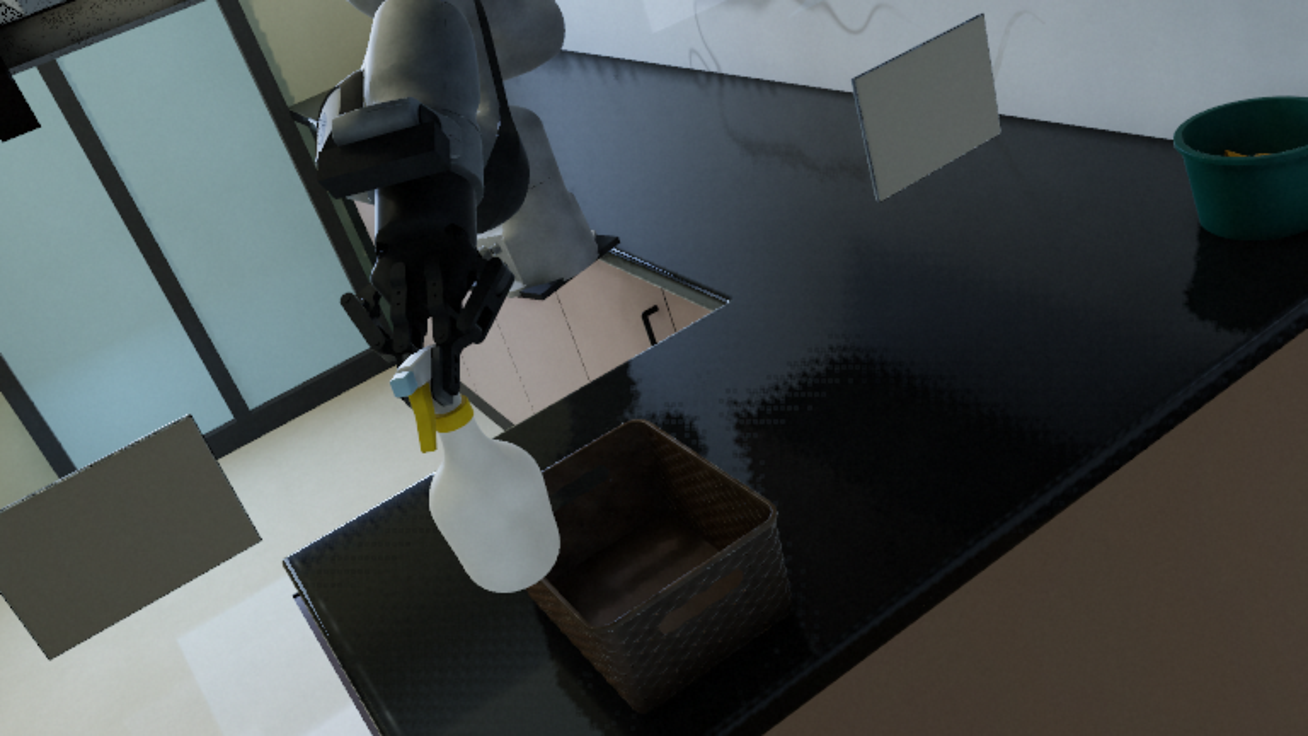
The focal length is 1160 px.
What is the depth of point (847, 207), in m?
1.62
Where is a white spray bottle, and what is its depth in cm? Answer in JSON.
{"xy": [498, 527], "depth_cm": 83.7}
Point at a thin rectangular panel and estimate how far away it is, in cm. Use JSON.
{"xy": [951, 82], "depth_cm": 81.4}
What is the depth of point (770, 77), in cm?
221.2
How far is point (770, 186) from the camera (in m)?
1.76
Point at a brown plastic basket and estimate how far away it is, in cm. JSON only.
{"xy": [654, 573], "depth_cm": 105.5}
